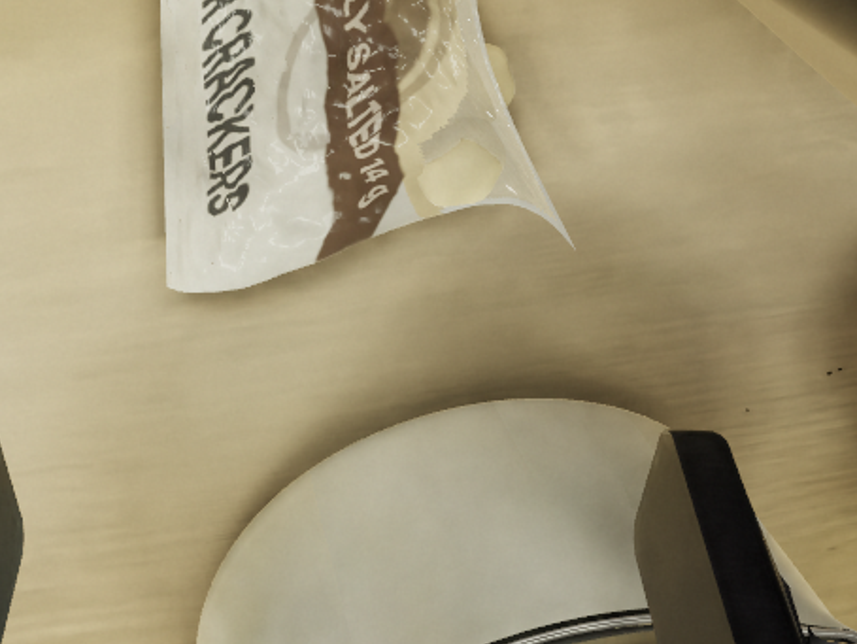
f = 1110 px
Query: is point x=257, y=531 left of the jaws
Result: Yes
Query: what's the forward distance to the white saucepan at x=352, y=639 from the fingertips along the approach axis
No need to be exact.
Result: About 3 cm
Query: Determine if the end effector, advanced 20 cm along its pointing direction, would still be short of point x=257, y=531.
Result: No
